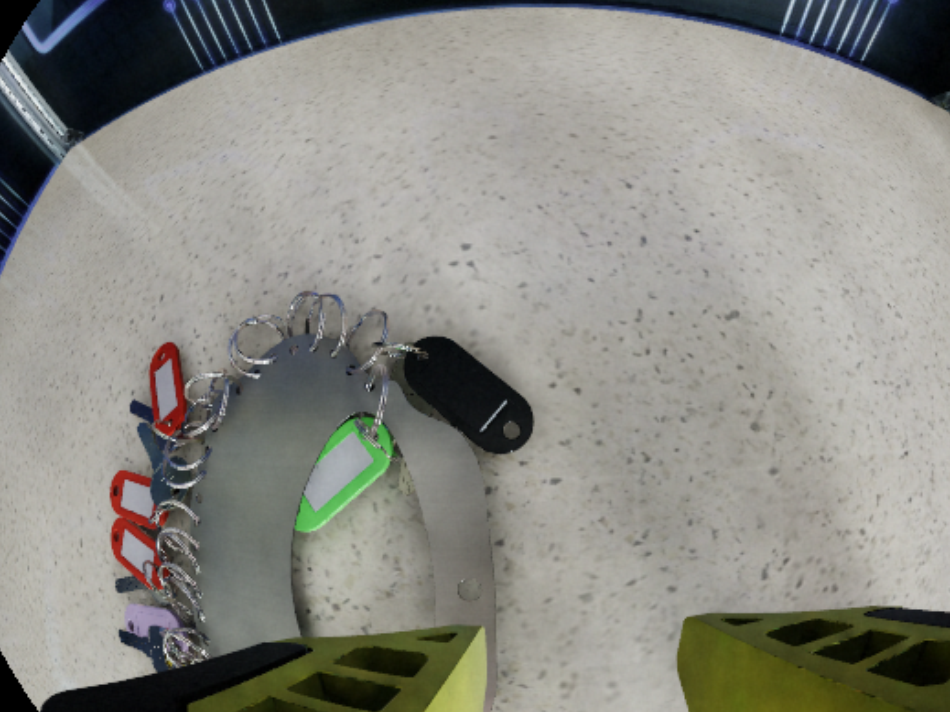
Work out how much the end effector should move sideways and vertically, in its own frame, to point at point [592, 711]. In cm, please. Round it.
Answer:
To line the gripper up with point [592, 711] in its own frame, it should move 1 cm right and 6 cm down.
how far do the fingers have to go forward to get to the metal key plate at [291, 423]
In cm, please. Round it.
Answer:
The metal key plate at [291, 423] is 6 cm ahead.
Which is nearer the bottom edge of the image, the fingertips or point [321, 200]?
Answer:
The fingertips are closer to the bottom edge than point [321, 200].
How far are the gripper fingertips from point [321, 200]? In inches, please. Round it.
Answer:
Looks like 8 in.
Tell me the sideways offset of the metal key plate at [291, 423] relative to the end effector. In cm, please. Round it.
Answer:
Something like 9 cm left.
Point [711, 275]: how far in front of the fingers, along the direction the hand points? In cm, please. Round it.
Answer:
Around 9 cm to go.
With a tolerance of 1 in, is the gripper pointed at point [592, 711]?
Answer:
no
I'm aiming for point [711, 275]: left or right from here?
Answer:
Right, that's it.
